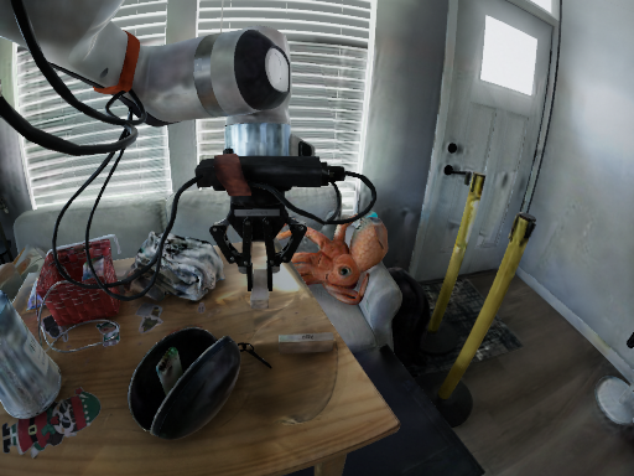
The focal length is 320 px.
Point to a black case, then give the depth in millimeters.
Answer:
(146, 393), 314 millimeters

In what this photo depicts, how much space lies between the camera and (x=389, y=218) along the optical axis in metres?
1.864

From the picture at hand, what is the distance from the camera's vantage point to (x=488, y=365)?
1.500 m

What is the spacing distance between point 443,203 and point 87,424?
204.1 centimetres

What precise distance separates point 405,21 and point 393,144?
687 millimetres

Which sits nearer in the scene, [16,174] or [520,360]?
[16,174]

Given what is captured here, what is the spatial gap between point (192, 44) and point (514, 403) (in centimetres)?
183.7

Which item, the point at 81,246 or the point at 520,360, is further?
the point at 520,360

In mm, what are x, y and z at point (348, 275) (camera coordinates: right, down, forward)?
(122, 146, 1210)

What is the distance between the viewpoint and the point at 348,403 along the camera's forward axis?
34.9 cm

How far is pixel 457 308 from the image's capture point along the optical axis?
6.393 ft

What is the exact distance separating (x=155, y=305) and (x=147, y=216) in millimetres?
1016

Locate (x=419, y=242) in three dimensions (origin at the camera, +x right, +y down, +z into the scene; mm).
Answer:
(667, 28, 1990)

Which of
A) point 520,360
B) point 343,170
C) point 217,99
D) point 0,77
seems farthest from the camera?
point 520,360

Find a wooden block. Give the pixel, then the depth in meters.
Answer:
(258,298), 0.422 meters

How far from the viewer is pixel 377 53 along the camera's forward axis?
138.6 cm

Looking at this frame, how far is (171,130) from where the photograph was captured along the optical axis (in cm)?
132.6

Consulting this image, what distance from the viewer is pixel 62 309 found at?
0.378 meters

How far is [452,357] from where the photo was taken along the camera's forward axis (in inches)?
61.28
